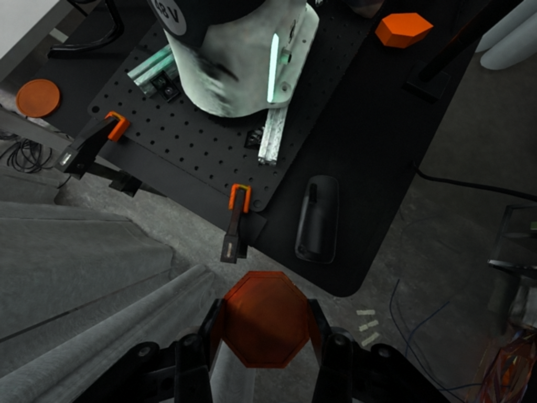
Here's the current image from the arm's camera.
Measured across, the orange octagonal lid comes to 2.4 inches.
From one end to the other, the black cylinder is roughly 4.4 inches.
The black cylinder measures 1.9 inches across.
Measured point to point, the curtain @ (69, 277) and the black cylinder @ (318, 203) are 26.6 inches apart.
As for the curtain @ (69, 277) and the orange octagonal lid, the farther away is the curtain.
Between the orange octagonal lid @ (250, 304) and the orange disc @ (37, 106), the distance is 17.5 inches.
